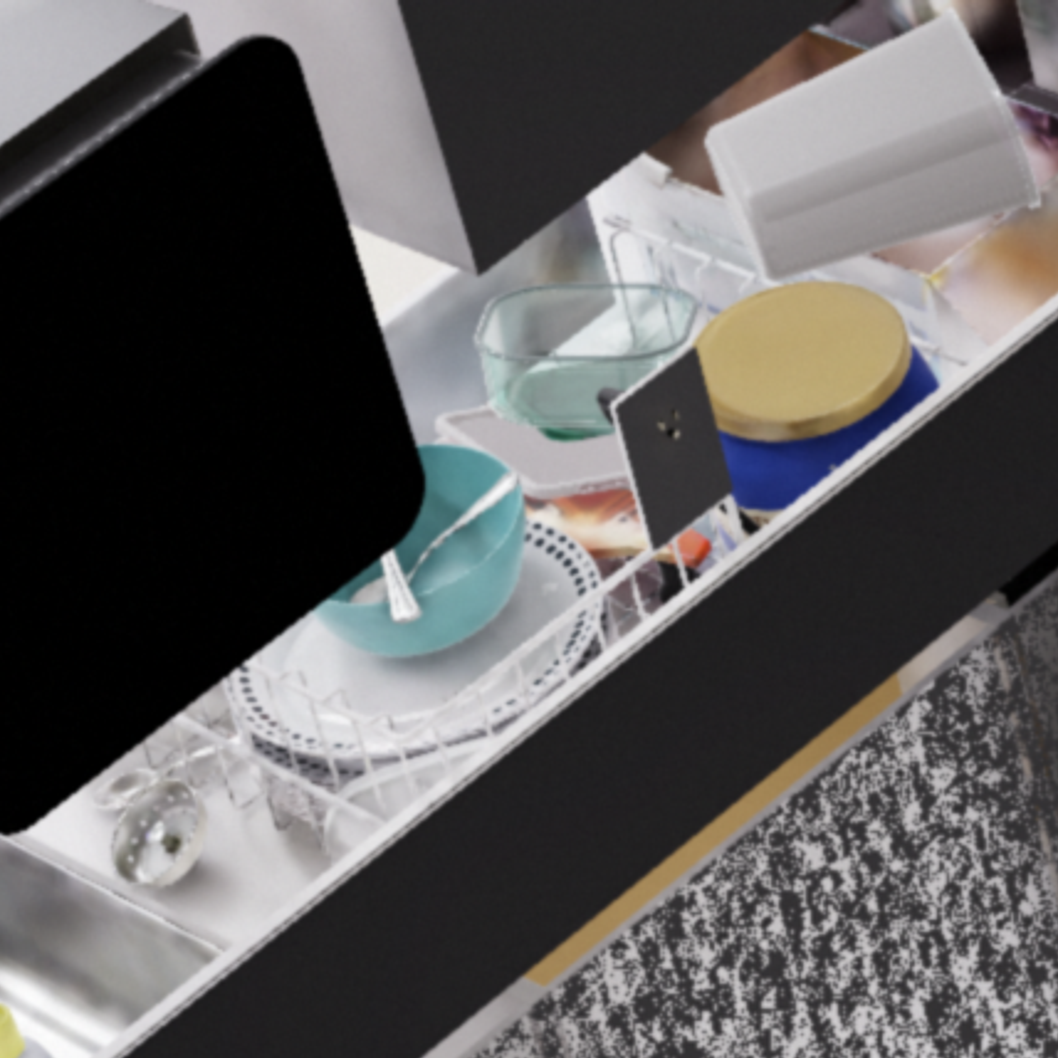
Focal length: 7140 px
How far is the plastic container seen at (863, 169) from where the picture was taken? Reply in plain English.
Answer: Approximately 16.1 feet.
How broad is the plastic container seen at (863, 169)? Reply in plain English.
Answer: Roughly 0.7 feet.
